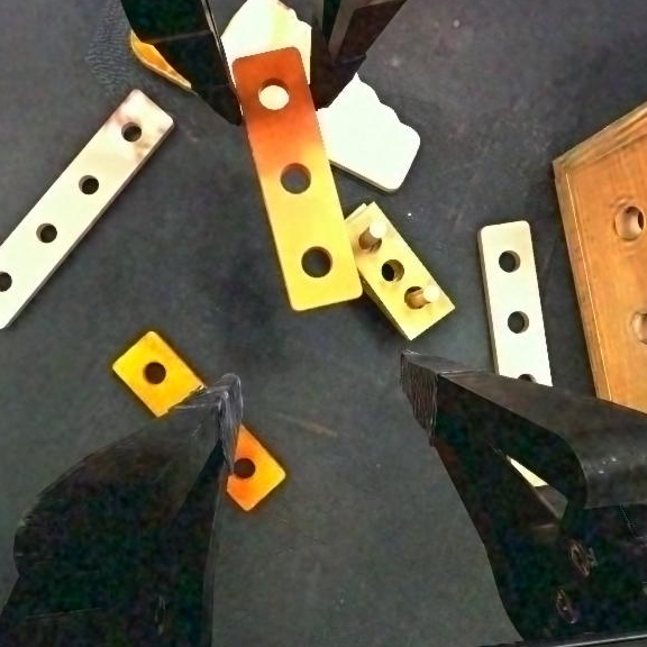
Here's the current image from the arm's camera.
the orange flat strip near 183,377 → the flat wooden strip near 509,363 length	18.4 centimeters
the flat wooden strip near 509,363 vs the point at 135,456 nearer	the point at 135,456
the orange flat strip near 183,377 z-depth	24.2 centimeters
